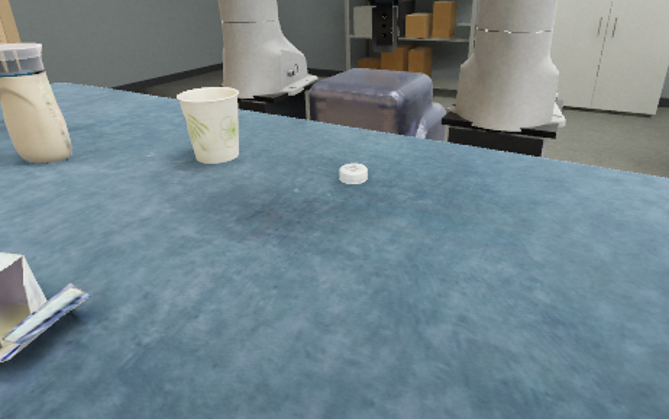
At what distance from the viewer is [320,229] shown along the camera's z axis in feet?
1.32

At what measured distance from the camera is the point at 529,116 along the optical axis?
61.0 cm

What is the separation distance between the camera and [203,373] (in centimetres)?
26.8

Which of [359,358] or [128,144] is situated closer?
[359,358]

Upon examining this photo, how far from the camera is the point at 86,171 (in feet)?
1.80

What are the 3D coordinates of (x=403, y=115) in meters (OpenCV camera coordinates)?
(0.131, -0.176, 0.774)

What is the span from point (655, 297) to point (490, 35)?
426 mm

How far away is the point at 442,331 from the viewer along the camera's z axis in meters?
0.28

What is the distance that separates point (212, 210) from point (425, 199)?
0.714ft

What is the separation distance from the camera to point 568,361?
257 millimetres

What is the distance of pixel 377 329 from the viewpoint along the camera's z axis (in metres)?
0.29

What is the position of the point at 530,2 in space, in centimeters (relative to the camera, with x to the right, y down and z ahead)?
(26.8, -28.2, 54.2)

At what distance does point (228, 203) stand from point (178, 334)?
0.18m

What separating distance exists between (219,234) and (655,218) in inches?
16.15

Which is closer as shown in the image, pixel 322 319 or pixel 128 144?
pixel 322 319

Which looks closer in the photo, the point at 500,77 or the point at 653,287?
the point at 653,287

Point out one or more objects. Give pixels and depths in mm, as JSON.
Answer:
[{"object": "paper cup", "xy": [209, 134], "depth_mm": 531}, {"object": "cream bottle", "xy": [49, 142], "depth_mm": 560}]

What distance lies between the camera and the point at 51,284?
35.1 cm
